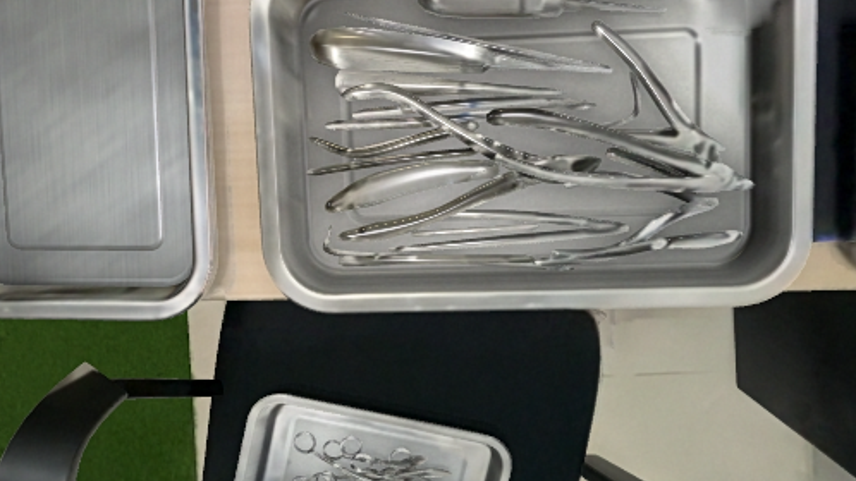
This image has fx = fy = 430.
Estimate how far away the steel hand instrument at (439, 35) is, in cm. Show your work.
Actual span ≈ 15.0 cm
Edge pixels: (354, 18), (592, 66)
Span in pixels = √((592 − 354)² + (66 − 18)²) = 243 px
Distance from the camera = focal length × actual span / span in pixels = 430 × 15.0 / 243 = 26.5 cm
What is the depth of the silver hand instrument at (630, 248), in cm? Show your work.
Actual span ≈ 13.0 cm
Edge pixels: (533, 261), (742, 234)
Span in pixels = √((742 − 533)² + (261 − 234)²) = 211 px
Distance from the camera = focal length × actual span / span in pixels = 430 × 13.0 / 211 = 26.5 cm
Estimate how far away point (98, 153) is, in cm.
27.9
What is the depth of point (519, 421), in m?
0.542
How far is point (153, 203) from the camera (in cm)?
27.9
